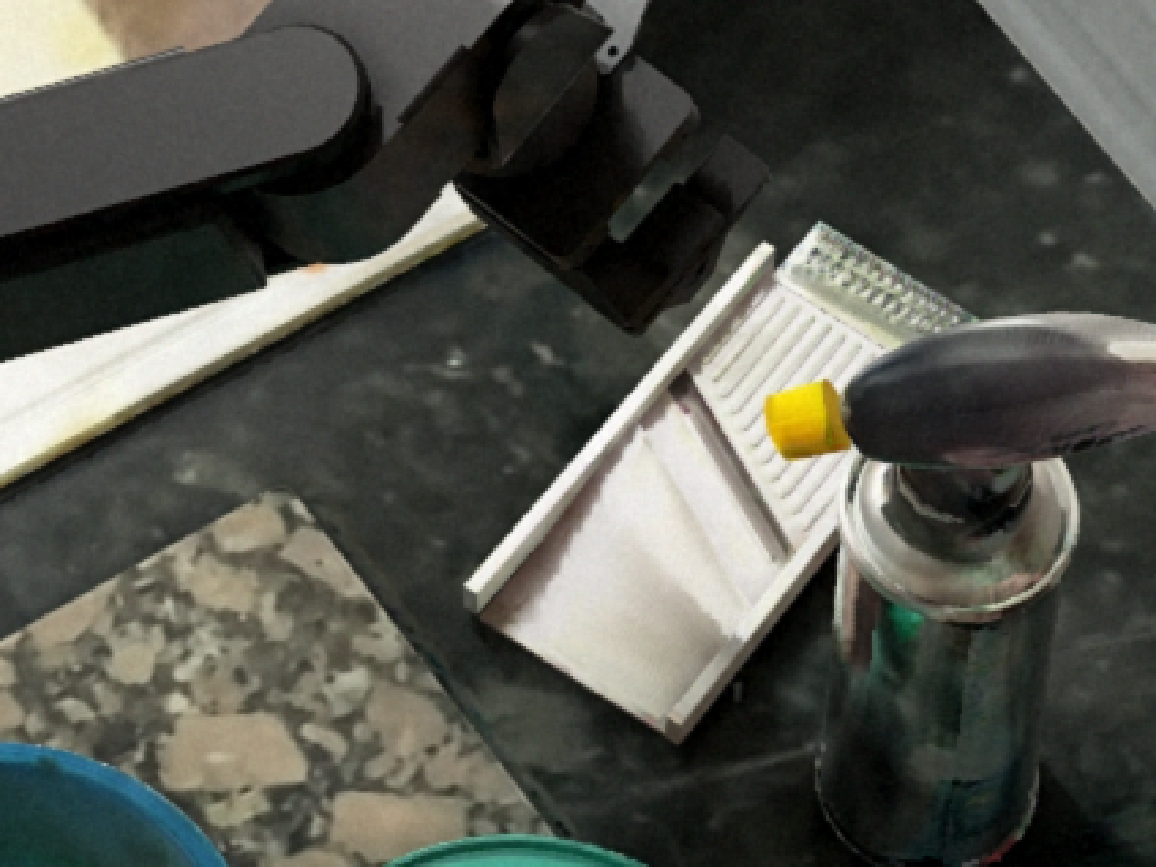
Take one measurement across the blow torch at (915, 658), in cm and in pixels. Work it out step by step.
True size ≈ 6.9 cm
Opposite edges: (831, 652), (1049, 668)
Size in pixels = √((1049 − 831)² + (668 − 652)²) = 219 px
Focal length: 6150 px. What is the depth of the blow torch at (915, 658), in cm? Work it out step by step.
Distance from the camera = focal length × true size ÷ size in pixels = 6150 × 6.9 ÷ 219 = 193.8 cm
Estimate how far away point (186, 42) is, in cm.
217.6
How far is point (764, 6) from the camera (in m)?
2.200
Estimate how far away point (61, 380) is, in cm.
210.1
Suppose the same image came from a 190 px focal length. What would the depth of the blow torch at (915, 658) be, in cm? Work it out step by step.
Distance from the camera = focal length × true size ÷ size in pixels = 190 × 6.9 ÷ 219 = 6.0 cm
